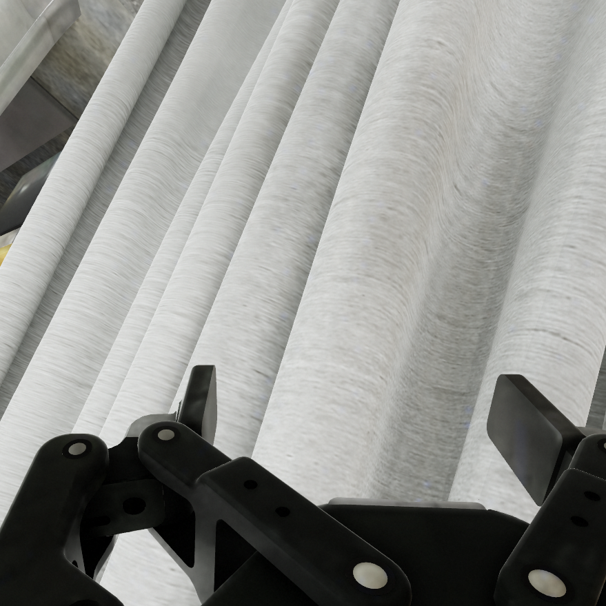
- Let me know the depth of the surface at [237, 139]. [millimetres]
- Approx. 455mm.
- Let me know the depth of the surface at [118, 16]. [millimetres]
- Approx. 1744mm.
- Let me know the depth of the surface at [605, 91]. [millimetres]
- Approx. 312mm.
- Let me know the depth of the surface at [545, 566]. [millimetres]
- Approx. 78mm.
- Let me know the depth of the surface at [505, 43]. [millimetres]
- Approx. 416mm.
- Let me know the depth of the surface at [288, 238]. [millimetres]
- Approx. 350mm.
